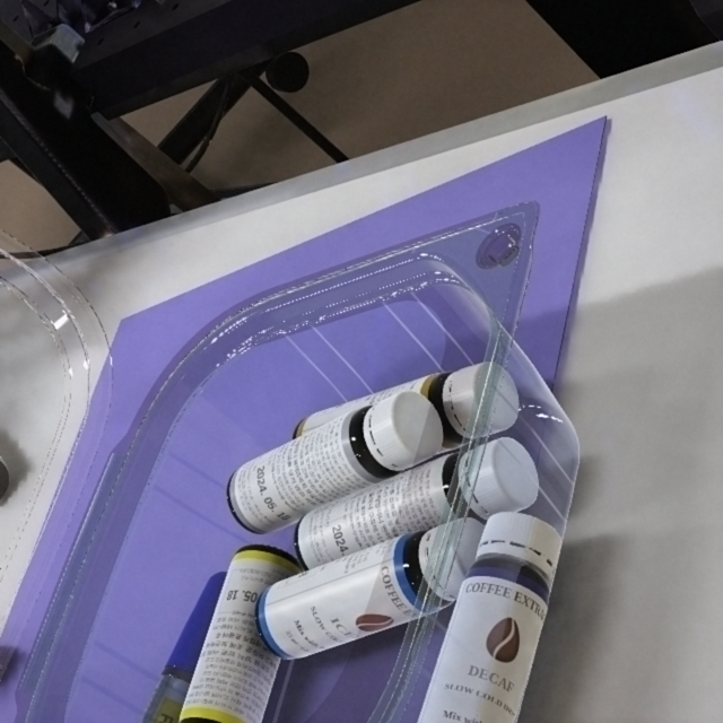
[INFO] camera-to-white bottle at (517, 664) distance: 47 centimeters
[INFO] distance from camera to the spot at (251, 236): 75 centimeters
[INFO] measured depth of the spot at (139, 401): 73 centimeters
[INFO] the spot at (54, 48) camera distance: 88 centimeters
